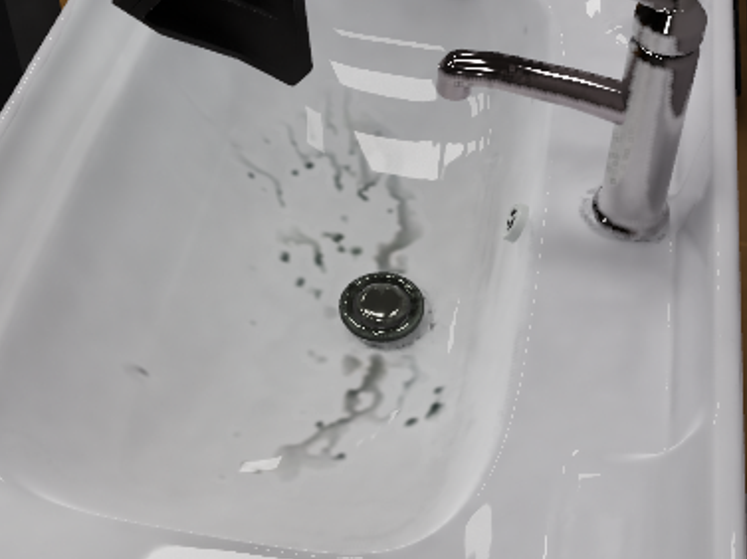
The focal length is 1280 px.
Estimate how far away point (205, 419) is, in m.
0.79
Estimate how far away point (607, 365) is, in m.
0.69
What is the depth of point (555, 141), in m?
0.82
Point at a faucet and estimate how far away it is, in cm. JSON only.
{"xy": [633, 185], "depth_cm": 73.5}
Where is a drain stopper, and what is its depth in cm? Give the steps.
Pixel: (369, 302)
Opposite edges: (357, 304), (408, 304)
Size in pixels = 408 − 357 = 51 px
True size ≈ 3.4 cm
Distance = focal length × true size / size in pixels = 1280 × 3.4 / 51 = 85.3 cm
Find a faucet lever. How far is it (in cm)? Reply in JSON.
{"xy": [672, 26], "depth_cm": 65.8}
